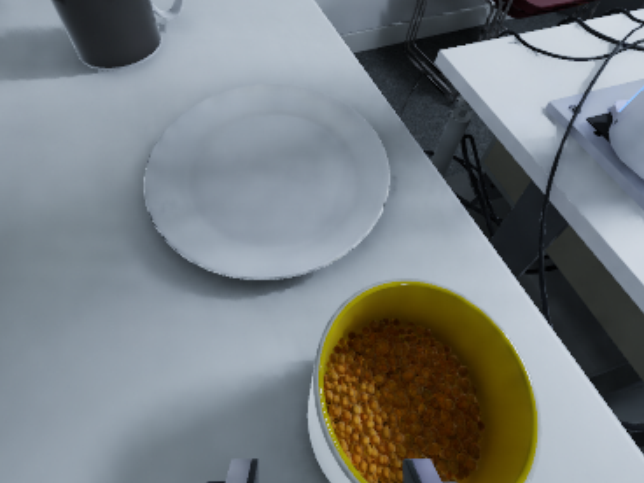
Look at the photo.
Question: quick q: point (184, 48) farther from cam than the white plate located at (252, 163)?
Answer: Yes.

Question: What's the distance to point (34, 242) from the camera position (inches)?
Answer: 11.2 inches.

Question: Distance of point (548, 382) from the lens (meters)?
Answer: 0.267 meters.

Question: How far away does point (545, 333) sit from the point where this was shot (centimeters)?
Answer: 28.0 centimeters.

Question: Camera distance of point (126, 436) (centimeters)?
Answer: 23.9 centimeters.

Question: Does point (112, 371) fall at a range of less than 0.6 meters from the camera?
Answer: Yes.

